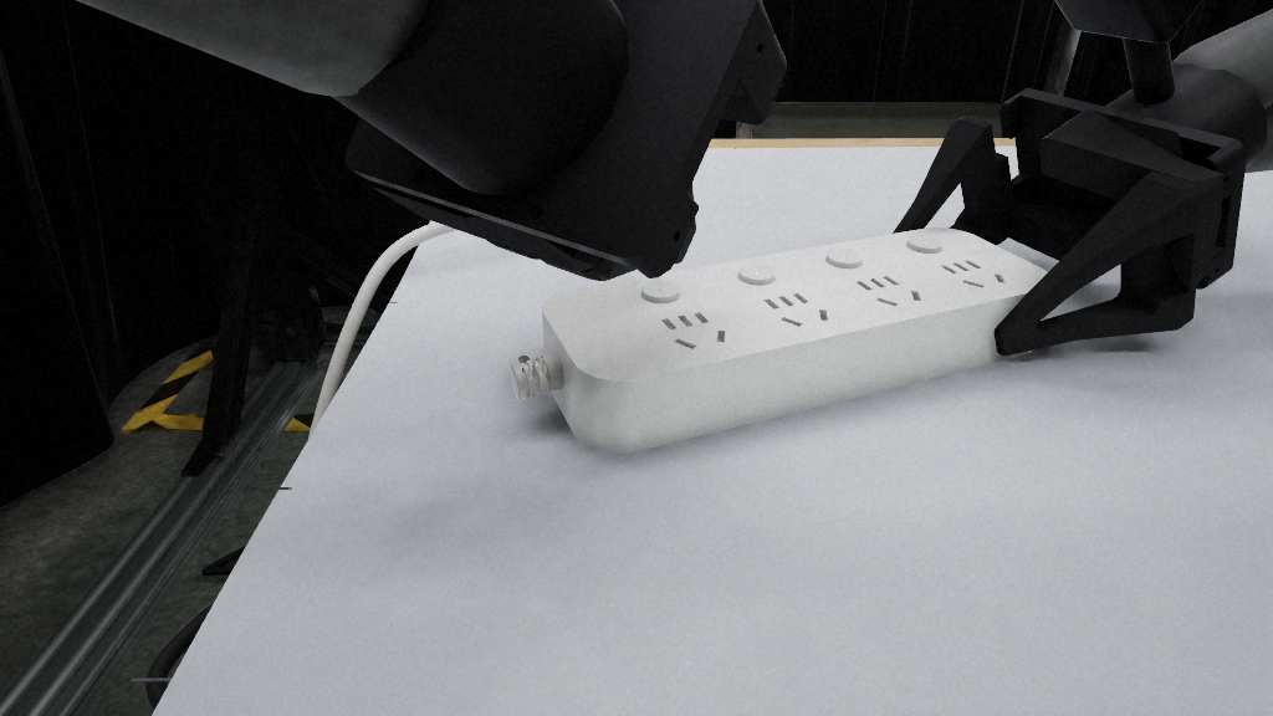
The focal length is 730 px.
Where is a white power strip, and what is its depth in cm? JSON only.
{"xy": [693, 372], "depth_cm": 23.5}
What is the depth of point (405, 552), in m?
0.20
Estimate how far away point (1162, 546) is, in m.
0.21
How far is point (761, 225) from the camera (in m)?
0.42
